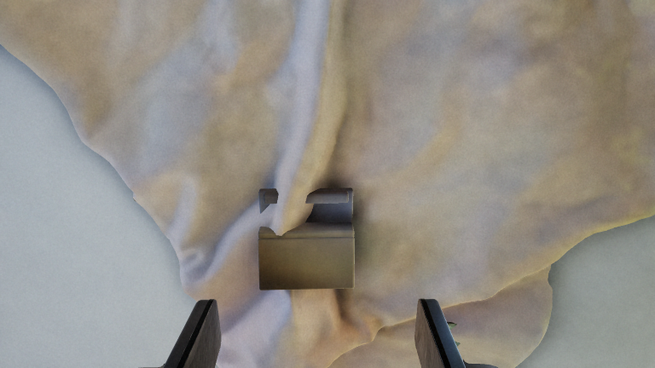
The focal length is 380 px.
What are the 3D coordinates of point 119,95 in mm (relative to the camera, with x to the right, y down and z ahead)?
(-90, -38, 163)

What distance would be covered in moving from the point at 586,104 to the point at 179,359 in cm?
17.9

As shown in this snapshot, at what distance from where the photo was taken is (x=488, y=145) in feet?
0.548

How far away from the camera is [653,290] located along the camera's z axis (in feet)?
0.687

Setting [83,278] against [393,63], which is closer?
[393,63]

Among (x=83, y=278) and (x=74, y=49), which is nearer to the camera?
(x=74, y=49)

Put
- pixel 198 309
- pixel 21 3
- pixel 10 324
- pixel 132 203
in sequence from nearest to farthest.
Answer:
pixel 198 309 < pixel 21 3 < pixel 132 203 < pixel 10 324

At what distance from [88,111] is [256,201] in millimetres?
81

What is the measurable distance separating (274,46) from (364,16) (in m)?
0.039

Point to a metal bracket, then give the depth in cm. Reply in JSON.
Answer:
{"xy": [326, 267], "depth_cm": 16.8}

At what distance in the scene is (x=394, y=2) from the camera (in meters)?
0.149

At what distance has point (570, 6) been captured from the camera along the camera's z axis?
0.147m

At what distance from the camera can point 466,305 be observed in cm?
19.7

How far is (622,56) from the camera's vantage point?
157mm

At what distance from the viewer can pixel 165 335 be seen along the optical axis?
8.52 inches

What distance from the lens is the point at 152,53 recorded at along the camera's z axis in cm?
15.9

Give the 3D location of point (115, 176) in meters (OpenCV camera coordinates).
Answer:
(-0.103, -0.004, 0.182)

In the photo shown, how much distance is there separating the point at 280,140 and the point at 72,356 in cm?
18.4
